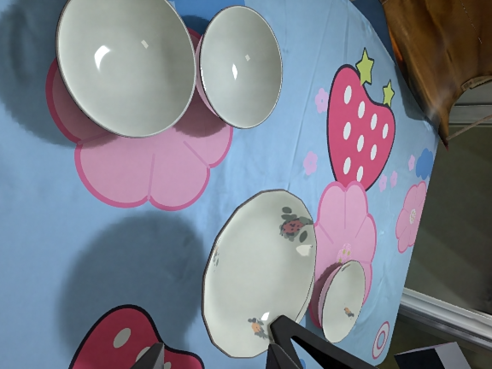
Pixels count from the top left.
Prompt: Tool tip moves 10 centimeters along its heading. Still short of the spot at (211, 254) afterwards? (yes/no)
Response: no

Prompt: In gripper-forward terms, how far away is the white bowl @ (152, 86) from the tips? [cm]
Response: 15.1 centimeters

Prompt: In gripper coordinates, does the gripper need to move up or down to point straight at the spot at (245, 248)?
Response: down

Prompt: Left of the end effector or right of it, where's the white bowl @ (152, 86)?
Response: left

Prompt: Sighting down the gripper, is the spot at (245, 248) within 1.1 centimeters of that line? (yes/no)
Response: no

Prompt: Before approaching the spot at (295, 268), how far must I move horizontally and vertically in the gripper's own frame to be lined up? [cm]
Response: 5.9 centimeters to the right and 4.9 centimeters down

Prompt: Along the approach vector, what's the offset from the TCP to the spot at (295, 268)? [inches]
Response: 5.8 inches

